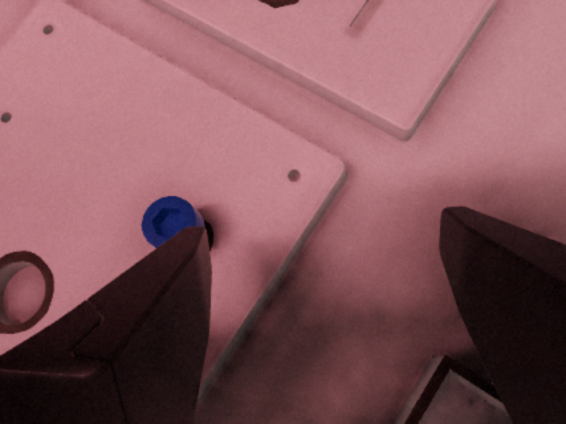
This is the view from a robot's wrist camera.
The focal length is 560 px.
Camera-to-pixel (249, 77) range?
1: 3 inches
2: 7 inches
2
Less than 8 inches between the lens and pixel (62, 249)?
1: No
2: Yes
2
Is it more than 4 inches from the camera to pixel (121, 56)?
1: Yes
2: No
1
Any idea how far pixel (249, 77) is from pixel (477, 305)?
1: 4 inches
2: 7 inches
1
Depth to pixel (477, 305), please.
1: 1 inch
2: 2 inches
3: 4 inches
3
